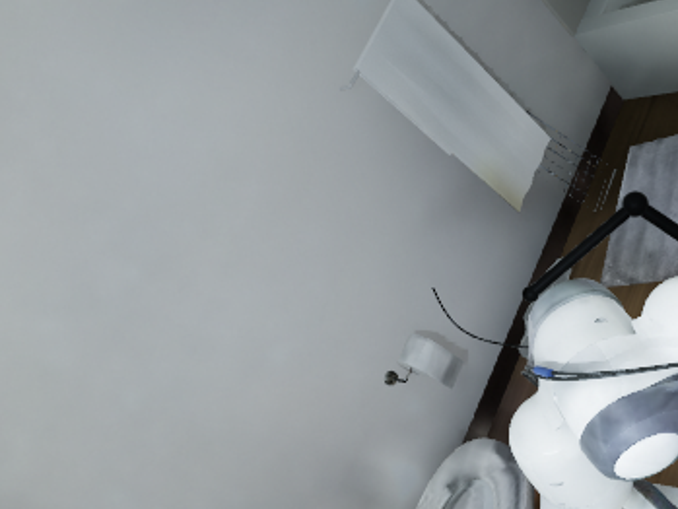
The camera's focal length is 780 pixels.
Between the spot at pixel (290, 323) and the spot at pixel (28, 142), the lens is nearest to the spot at pixel (28, 142).
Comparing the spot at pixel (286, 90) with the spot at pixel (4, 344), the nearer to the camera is the spot at pixel (4, 344).
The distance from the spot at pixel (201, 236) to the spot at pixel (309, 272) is 0.35 meters.
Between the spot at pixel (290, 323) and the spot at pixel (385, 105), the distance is 0.74 meters.
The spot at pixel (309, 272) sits 2.31 meters from the camera.
